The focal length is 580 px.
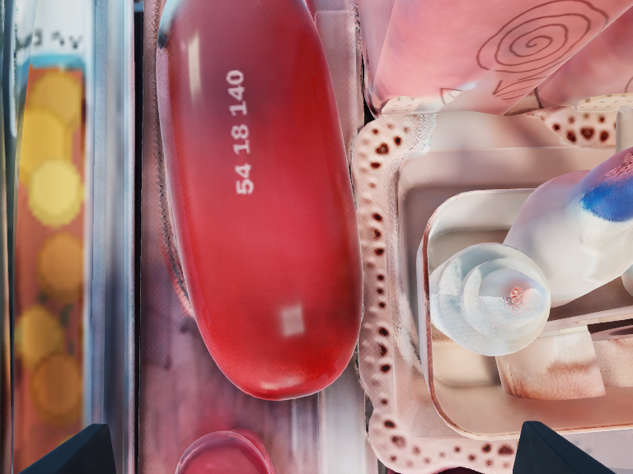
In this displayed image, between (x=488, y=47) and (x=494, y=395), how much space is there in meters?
0.136

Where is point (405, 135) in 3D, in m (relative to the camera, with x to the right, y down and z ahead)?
(0.038, -0.043, 0.245)

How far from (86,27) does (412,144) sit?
13.3 cm

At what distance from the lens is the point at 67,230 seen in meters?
0.198

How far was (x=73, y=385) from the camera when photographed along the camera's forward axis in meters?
0.190

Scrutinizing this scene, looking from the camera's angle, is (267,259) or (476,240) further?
(476,240)

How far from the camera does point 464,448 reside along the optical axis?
22.8cm

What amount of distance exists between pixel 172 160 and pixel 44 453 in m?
0.108

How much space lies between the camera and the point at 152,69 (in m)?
0.252

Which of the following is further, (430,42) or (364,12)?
(364,12)

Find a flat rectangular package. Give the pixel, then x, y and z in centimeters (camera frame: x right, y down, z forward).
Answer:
[67, 364], at (-8.2, 4.2, 19.1)

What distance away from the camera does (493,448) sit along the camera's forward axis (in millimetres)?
228

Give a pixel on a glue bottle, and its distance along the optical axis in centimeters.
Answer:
(460, 304), 17.4 centimeters

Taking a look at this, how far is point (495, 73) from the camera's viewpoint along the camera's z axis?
20.8 cm

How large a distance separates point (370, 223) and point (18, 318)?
13.4 cm

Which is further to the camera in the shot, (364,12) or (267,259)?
(364,12)

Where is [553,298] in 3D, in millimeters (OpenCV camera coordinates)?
(87, 23, 214)

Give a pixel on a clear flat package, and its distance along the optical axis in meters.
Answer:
(122,116), 0.214 meters

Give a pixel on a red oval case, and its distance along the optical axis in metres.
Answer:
(274, 96), 0.210 metres

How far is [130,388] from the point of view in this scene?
0.205 m

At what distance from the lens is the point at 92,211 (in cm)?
20.0
